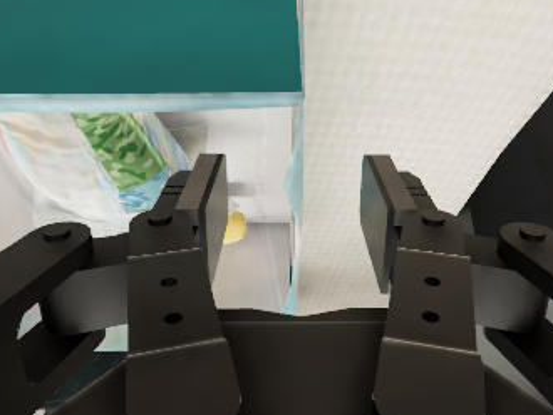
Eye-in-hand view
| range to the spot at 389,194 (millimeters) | 128 |
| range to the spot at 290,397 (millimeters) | 74 |
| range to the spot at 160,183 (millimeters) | 294 |
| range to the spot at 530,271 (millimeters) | 102 |
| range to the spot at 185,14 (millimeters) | 175 |
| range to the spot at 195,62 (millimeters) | 165 |
